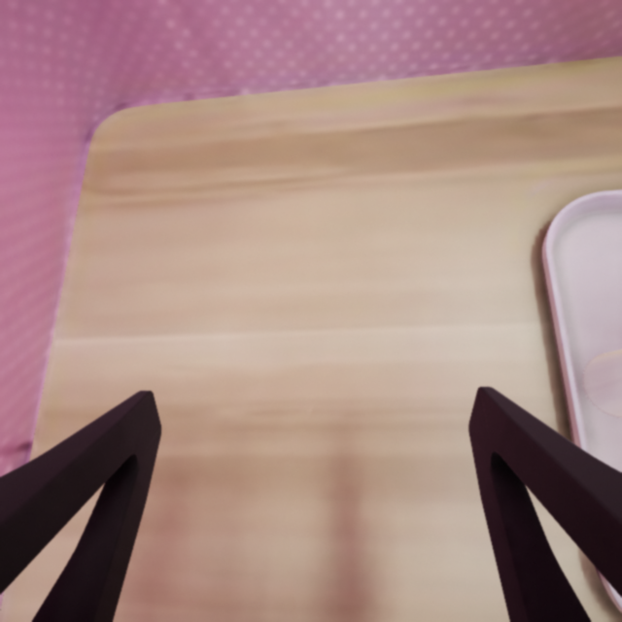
<question>Which one is more in the foreground, the spot at (114, 580) or the spot at (176, 515)?</question>
<answer>The spot at (114, 580).</answer>
<question>Which one is more in the foreground, the spot at (528, 78) or the spot at (306, 455)?</question>
<answer>The spot at (306, 455).</answer>
<question>What's the camera's distance to the spot at (10, 592)? Measure in millimeters.</question>
<answer>About 246 mm.</answer>
<question>How far from the camera would you say the spot at (168, 452) is? Measure in millimeters.</question>
<answer>About 258 mm.</answer>
